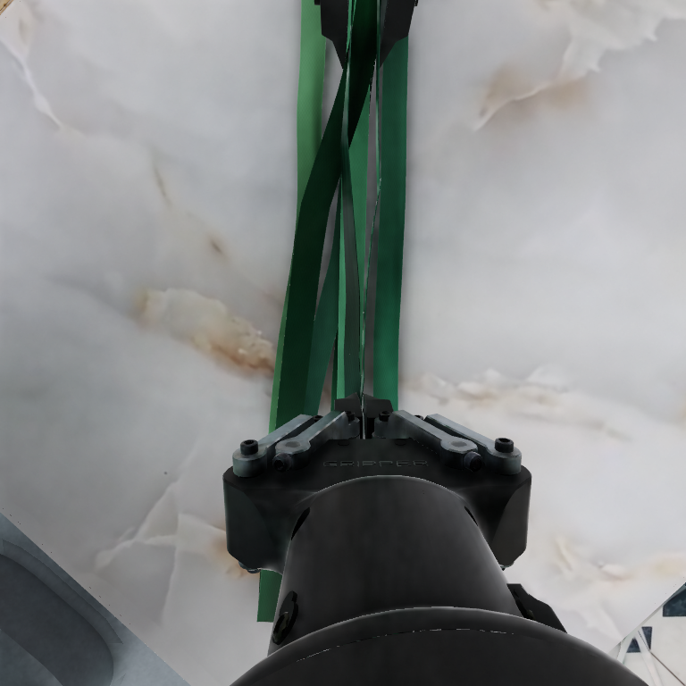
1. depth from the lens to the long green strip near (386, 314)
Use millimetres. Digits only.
256
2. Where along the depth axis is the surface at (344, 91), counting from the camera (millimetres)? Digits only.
218
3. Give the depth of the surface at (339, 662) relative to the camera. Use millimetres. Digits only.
38
